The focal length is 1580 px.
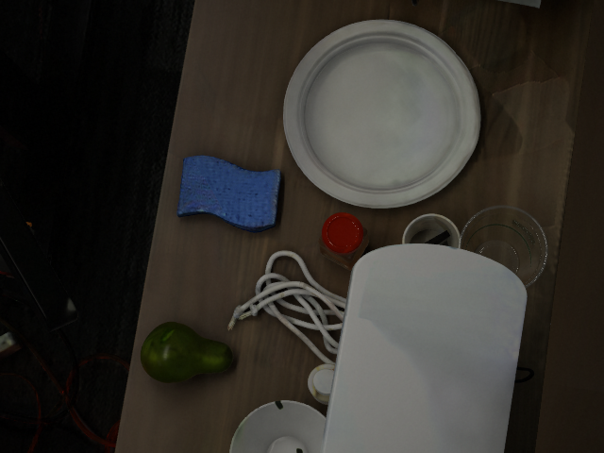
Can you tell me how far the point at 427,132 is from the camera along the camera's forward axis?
178.5 centimetres

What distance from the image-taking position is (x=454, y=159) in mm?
1760

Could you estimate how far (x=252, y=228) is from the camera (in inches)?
69.33

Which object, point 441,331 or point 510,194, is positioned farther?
point 510,194

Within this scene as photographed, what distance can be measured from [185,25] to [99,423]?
74.2 cm

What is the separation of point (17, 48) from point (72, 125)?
19.2 cm

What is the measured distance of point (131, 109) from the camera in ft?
9.508

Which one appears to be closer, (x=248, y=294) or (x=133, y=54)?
(x=248, y=294)

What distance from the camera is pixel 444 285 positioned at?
1.450 meters

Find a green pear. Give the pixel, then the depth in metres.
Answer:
[182,353], 1.700 metres

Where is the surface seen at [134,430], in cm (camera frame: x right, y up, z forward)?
(-18.5, -22.5, 174.8)

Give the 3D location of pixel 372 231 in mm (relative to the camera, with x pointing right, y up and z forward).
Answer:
(79, -6, 1771)

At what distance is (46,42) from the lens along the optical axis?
2874 millimetres

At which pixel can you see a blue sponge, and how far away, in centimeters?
(259, 210), 175.7 centimeters

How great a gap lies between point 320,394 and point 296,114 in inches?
12.71

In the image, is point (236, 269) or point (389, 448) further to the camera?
point (236, 269)

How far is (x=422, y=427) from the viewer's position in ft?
4.680

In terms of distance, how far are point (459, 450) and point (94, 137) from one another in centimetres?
160.3

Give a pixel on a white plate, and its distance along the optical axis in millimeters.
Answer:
[399,117], 1789 millimeters

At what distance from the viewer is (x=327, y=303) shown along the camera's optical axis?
174.0 centimetres
